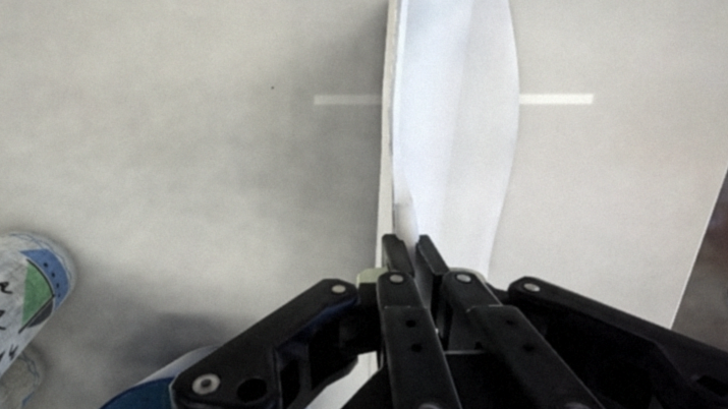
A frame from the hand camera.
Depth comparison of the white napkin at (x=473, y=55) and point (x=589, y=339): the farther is the white napkin at (x=473, y=55).
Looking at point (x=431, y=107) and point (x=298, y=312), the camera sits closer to point (x=298, y=312).
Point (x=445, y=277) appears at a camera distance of 127 mm.
